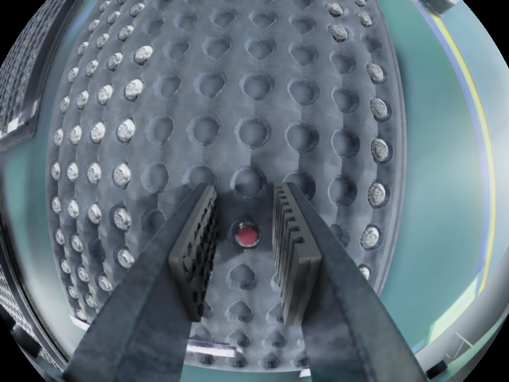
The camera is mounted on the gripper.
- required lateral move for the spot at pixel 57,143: left
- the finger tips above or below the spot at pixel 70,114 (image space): below
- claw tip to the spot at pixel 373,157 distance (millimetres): 58
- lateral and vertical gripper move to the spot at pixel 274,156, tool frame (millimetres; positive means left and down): -10, -19
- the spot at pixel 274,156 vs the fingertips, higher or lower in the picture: higher
